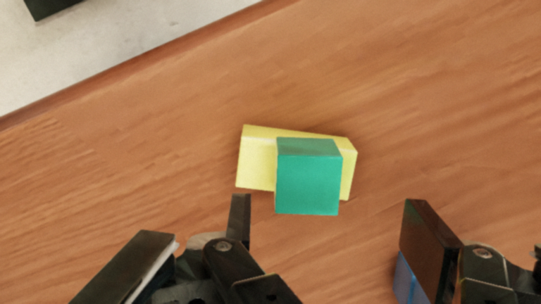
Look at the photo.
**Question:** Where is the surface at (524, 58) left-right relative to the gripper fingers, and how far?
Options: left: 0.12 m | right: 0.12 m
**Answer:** right: 0.12 m

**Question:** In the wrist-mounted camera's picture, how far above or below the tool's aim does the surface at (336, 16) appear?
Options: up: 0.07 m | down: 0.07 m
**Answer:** up: 0.07 m

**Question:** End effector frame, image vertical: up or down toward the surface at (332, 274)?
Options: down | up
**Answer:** down

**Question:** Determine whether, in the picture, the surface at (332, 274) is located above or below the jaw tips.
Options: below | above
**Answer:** below

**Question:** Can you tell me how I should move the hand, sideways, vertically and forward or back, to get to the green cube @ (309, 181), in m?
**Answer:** left: 0.00 m, then up: 0.00 m, then forward: 0.03 m

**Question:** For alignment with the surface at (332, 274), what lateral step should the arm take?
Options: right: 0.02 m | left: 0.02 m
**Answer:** right: 0.02 m

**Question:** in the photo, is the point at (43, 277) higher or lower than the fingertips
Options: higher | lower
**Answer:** lower

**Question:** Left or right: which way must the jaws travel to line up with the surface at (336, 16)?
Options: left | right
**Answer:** right

